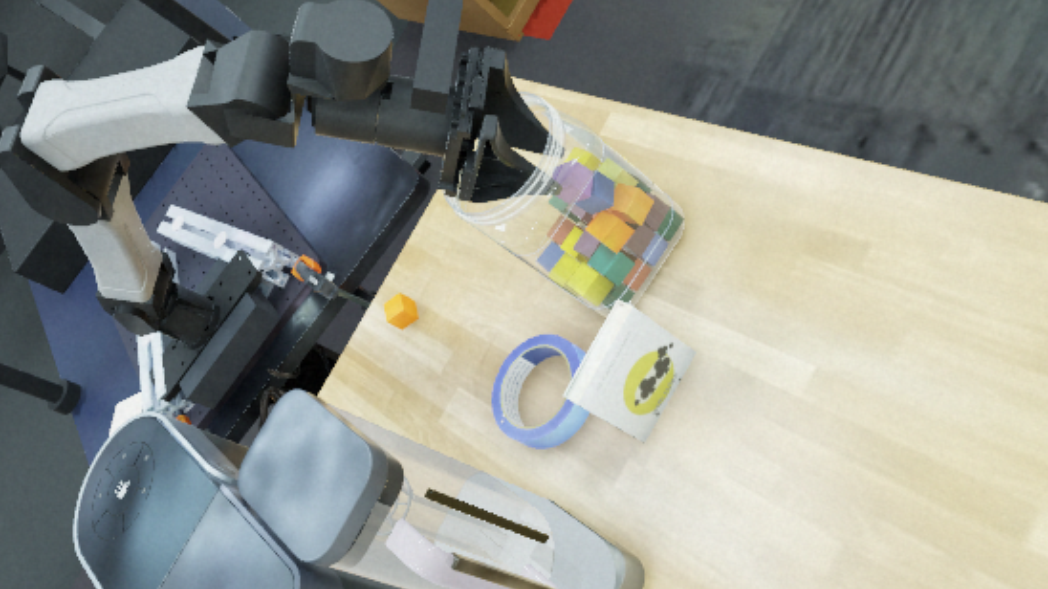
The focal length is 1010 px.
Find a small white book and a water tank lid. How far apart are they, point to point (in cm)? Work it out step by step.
Small white book: pixel (618, 362), depth ≈ 79.6 cm
Water tank lid: pixel (324, 456), depth ≈ 61.9 cm
Gap in the image plane ≈ 20.4 cm
Depth gap = 79.6 − 61.9 = 17.7 cm
Total distance = √(gap in the image plane² + depth gap²) = √(20.4² + 17.7²) = 27.0 cm
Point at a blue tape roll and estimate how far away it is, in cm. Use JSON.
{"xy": [559, 427], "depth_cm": 88.1}
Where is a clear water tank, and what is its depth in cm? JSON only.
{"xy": [528, 582], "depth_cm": 63.2}
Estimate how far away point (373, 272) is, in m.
2.43
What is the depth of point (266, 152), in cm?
145.7
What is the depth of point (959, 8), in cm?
171.7
